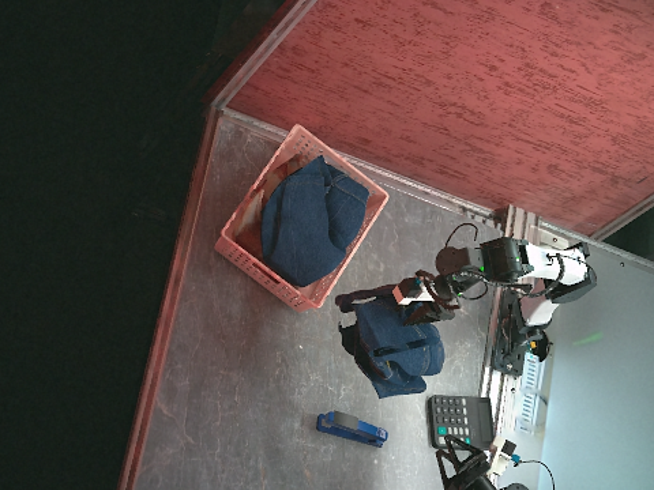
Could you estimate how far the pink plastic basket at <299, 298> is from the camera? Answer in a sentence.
The z-distance from the camera to the pink plastic basket at <299, 298> is 3.8 m.
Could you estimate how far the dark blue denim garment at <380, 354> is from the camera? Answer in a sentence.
The z-distance from the camera to the dark blue denim garment at <380, 354> is 3.5 m.
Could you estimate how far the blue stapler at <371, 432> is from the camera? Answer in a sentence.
The z-distance from the camera to the blue stapler at <371, 432> is 3.8 m.
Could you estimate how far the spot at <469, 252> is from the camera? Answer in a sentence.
The z-distance from the camera to the spot at <469, 252> is 3.4 m.
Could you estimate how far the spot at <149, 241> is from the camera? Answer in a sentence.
The z-distance from the camera to the spot at <149, 241> is 4.6 m.
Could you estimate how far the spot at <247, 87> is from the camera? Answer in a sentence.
The z-distance from the camera to the spot at <247, 87> is 3.9 m.
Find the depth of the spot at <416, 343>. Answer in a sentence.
The depth of the spot at <416, 343> is 3.6 m.
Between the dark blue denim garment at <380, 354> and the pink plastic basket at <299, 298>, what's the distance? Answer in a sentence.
In the real scene, the dark blue denim garment at <380, 354> and the pink plastic basket at <299, 298> are separated by 0.3 m, point to point.
